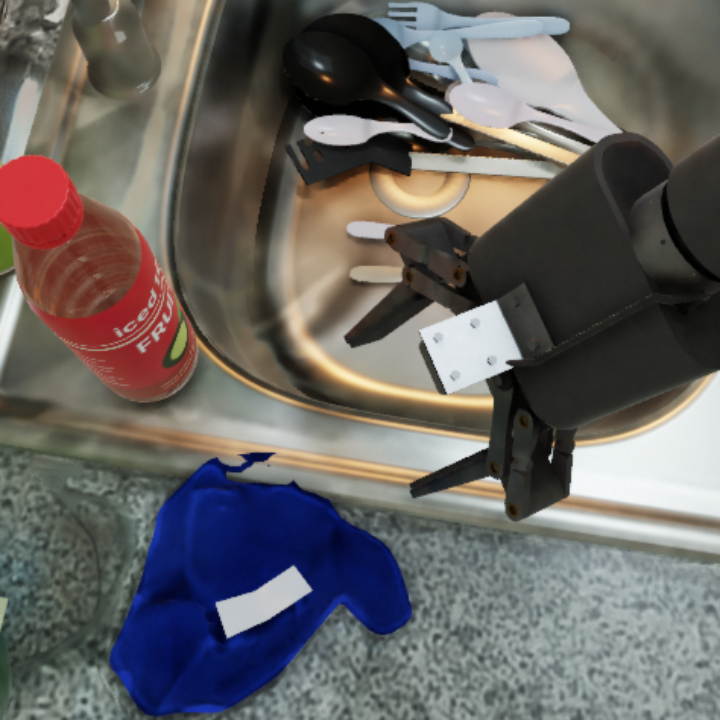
> Tell me if the blue cloth at 243,602 is beyond 12 inches from the camera. Yes or no?
Yes.
> Depth-wise, how much farther is the point at 307,378 than the metallic tap at 114,35 in inches?
6.2 inches more distance.
> What's the distance to the red drink bottle at 91,281 from the camera position in inches?
Approximately 16.7 inches.
> Can you measure the blue cloth at 243,602 to the black serving spoon at 322,58 in inches?
It comes to 18.6 inches.
> Does the camera see the point at 456,239 at a greater distance than the black serving spoon at 322,58? Yes or no?
No.
> What is the distance between the camera and the point at 502,503 in inches?
Roughly 22.6 inches.
